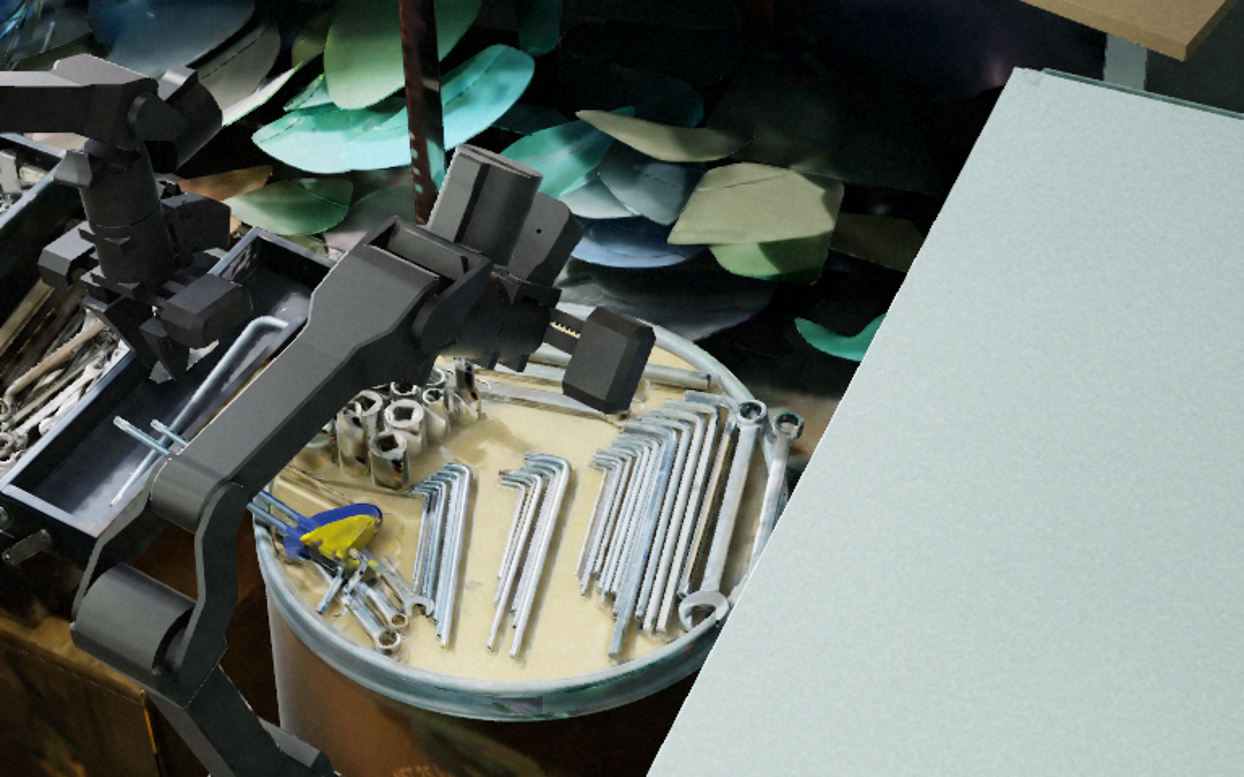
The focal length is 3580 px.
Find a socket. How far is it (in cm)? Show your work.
Pixel: (387, 442)
Edge pixels: (389, 430), (389, 490)
Apparent size = 490 - 430 = 60 px
Physical size: about 4.5 cm
Distance from the camera = focal length * physical size / apparent size = 3580 * 4.5 / 60 = 268.5 cm
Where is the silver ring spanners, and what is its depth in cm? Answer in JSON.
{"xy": [791, 434], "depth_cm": 270.4}
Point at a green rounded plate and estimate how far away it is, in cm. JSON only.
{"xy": [285, 201], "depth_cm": 317.7}
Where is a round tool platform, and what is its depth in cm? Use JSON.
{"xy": [493, 690], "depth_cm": 253.6}
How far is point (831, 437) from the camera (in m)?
2.06
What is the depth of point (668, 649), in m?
2.56
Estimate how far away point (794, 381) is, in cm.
308.1
